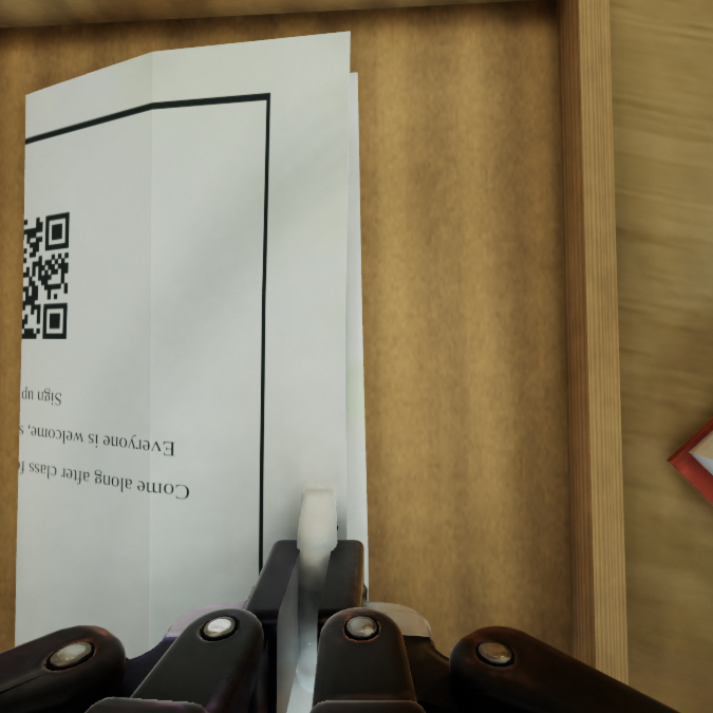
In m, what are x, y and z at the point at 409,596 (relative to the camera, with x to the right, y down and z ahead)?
(0.016, 0.071, 0.146)

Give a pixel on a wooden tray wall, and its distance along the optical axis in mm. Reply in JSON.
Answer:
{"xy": [581, 74], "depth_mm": 128}

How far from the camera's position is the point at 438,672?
0.070 metres

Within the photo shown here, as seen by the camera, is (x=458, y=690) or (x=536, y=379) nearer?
(x=458, y=690)

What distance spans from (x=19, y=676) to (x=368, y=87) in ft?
0.518

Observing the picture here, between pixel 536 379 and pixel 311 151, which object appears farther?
pixel 536 379

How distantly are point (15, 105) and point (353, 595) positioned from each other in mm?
181

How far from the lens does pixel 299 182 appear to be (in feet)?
0.404

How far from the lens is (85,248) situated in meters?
0.142

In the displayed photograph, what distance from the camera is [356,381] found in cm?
14.6

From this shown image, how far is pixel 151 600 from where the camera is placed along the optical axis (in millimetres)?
130

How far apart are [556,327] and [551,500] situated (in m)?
0.051

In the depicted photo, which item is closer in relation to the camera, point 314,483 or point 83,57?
point 314,483

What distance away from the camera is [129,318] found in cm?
13.5

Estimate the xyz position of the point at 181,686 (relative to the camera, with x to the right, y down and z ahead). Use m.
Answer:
(-0.021, 0.039, 0.059)

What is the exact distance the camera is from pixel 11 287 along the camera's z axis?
0.157m

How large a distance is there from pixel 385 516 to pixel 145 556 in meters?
0.067

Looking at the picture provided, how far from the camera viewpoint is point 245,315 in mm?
126
